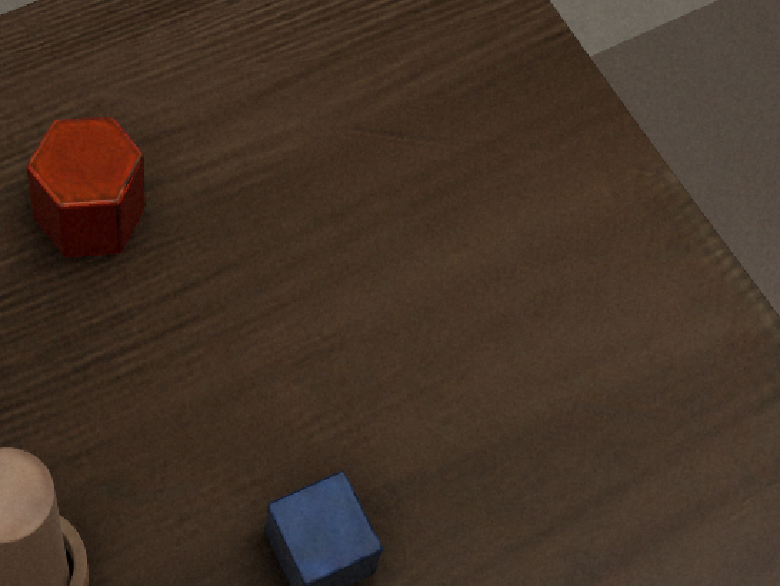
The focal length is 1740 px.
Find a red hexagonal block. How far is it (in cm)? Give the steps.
Location: (76, 186)
Edges: (82, 118), (90, 255)
Apparent size = sqrt((90 - 82)^2 + (255 - 118)^2) = 137 px
Actual size: about 5.2 cm
Depth = focal length * actual size / apparent size = 1740 * 5.2 / 137 = 66.0 cm
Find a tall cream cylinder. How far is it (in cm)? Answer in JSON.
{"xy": [20, 520], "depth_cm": 50.7}
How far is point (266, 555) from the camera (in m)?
0.601
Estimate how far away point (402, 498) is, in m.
0.617
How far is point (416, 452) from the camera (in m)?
0.626
